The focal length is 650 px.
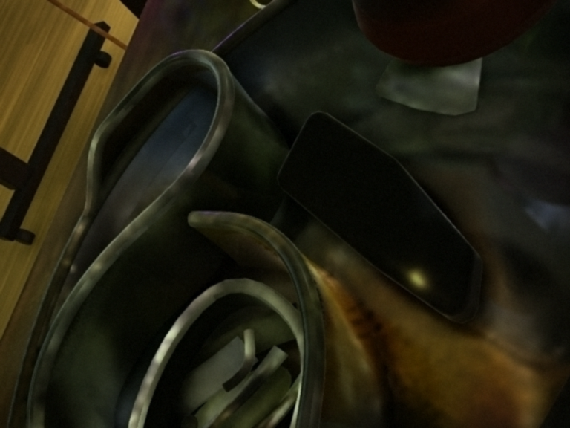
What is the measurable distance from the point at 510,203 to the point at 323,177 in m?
0.06

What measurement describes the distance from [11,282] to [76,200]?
55.66 inches

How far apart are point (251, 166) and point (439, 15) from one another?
0.11 m

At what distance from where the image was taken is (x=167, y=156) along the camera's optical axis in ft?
0.83

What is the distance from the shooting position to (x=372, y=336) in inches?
7.77

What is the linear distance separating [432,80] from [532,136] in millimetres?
41

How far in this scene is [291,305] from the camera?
0.19m

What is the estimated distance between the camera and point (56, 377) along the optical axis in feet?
0.67

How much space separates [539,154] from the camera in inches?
7.49

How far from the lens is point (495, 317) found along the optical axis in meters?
0.18

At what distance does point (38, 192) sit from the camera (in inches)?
67.64

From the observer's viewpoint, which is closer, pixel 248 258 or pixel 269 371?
pixel 269 371

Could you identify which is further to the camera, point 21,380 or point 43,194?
point 43,194

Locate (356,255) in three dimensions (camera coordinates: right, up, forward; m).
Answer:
(0.024, -0.014, 0.213)

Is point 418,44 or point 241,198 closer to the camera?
point 418,44

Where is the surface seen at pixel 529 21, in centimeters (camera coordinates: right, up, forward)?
(4.4, 3.5, 11.7)

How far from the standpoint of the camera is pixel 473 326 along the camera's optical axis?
7.23 inches
